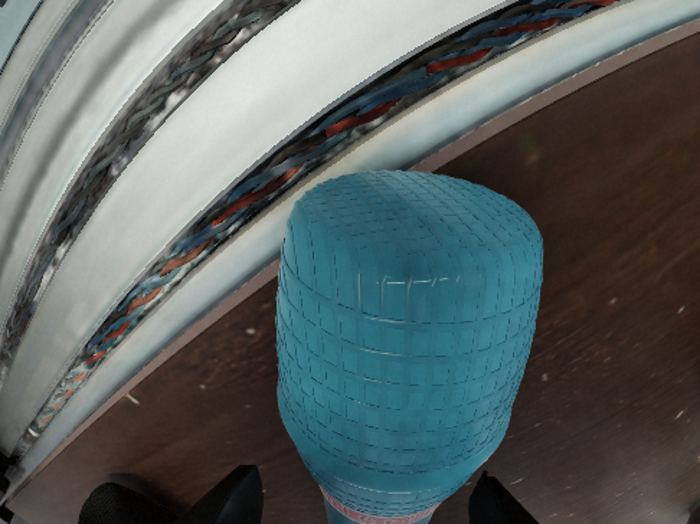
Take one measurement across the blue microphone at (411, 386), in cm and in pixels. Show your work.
Actual size ≈ 3.5 cm
Opposite edges: (279, 372), (515, 398)
Size in the image = √((515 - 279)² + (398 - 372)²) = 237 px
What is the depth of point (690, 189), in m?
0.073
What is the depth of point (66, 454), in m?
0.138
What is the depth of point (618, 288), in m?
0.090
